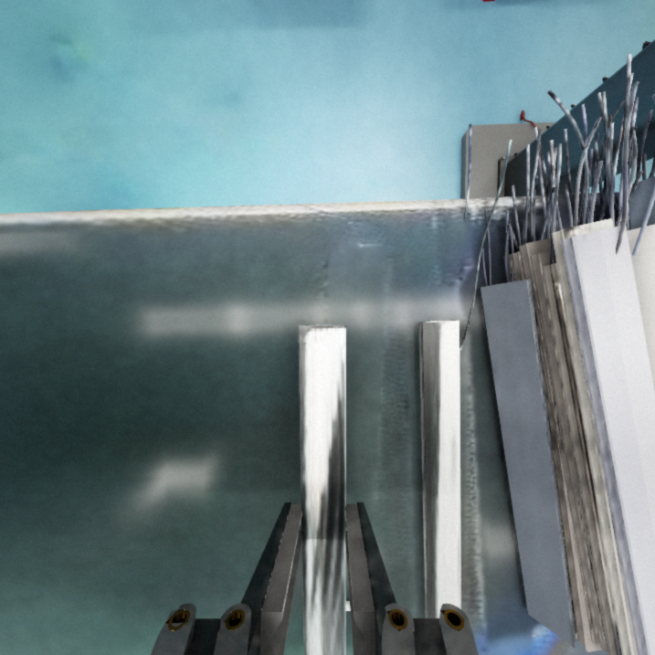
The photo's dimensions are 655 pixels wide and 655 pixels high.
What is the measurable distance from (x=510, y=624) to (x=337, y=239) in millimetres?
342

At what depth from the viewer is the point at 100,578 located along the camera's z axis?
0.635ft

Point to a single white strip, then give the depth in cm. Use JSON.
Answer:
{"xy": [331, 577], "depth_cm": 14.2}

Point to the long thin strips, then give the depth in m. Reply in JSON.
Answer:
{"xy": [586, 484], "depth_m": 0.136}

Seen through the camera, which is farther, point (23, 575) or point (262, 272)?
point (23, 575)

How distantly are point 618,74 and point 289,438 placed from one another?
0.930m

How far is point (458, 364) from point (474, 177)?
37.19 inches

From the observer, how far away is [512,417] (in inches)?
6.33

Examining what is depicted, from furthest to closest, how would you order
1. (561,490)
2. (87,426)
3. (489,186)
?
(489,186), (87,426), (561,490)

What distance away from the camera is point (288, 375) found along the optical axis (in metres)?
0.174

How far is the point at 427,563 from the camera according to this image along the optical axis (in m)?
0.177

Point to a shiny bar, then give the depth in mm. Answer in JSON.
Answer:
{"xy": [445, 435], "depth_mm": 167}

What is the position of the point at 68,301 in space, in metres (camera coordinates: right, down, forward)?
(-0.190, -0.019, 0.174)

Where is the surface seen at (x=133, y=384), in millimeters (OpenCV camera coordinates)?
(-146, 42, 178)

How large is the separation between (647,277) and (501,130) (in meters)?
1.023

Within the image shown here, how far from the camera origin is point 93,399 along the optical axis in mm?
180

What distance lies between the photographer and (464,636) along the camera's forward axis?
7.0cm

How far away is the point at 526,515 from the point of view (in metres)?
0.167

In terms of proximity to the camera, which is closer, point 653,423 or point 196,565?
point 653,423

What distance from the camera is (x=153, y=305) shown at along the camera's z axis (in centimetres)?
17.2
